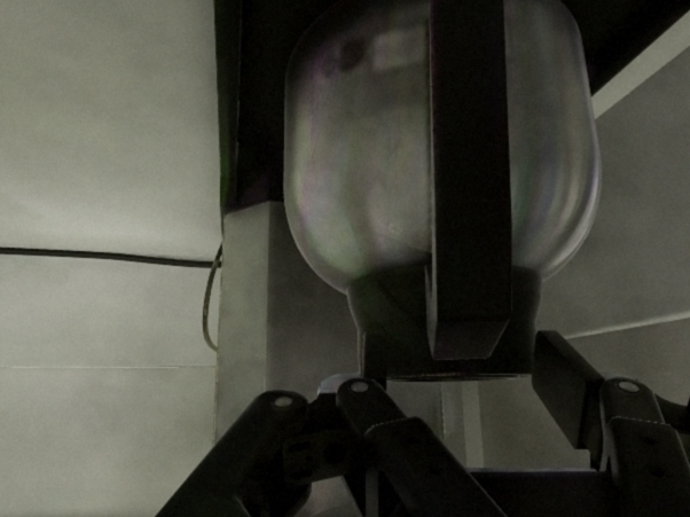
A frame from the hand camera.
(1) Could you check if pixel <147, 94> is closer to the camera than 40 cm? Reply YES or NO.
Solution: YES
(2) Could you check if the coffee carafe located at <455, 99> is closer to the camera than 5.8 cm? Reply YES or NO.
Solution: NO
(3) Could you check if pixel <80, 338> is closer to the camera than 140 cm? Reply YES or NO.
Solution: YES
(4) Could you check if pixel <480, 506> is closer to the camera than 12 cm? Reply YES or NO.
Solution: YES
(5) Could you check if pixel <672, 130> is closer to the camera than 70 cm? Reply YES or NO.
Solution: YES
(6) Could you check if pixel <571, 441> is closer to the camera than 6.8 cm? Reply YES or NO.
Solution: NO
